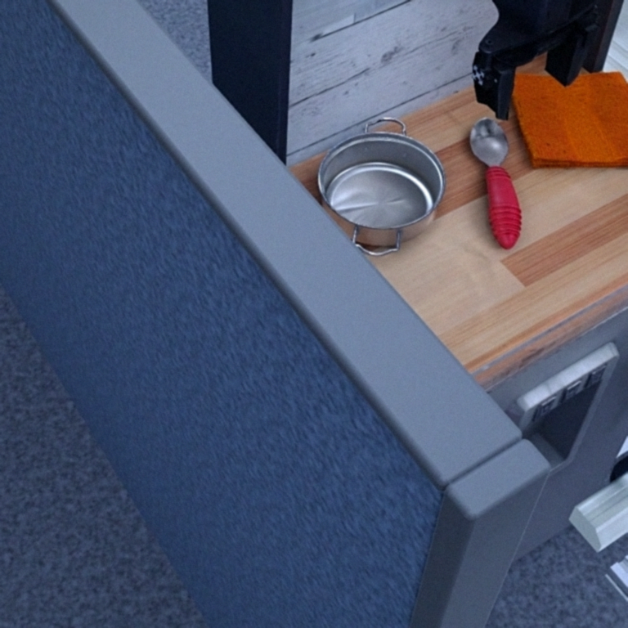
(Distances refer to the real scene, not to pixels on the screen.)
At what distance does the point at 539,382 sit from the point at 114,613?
25.35 inches

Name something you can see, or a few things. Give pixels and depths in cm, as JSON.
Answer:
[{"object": "round metal container", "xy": [401, 181], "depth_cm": 83.9}, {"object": "red handled spoon", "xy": [486, 135], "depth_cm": 87.0}]

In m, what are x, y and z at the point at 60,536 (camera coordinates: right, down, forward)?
(-0.318, 0.279, 1.291)

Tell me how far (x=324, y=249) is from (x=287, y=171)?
55 millimetres

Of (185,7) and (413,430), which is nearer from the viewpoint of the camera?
(413,430)

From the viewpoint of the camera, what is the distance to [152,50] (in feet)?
1.872

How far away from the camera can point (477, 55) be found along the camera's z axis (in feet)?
2.209

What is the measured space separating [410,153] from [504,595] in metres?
0.654

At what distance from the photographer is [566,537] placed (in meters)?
1.304

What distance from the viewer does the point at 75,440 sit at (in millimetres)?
1374

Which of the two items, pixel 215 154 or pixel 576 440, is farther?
pixel 576 440

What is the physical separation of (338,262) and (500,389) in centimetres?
37.1

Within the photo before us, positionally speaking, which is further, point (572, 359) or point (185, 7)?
point (185, 7)

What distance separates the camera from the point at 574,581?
1.269 m

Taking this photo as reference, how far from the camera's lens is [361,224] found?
76.9 cm

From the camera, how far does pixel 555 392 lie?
86.1 cm

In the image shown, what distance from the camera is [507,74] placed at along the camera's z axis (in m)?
0.666

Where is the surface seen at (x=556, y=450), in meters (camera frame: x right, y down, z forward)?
(0.242, 0.136, 1.028)
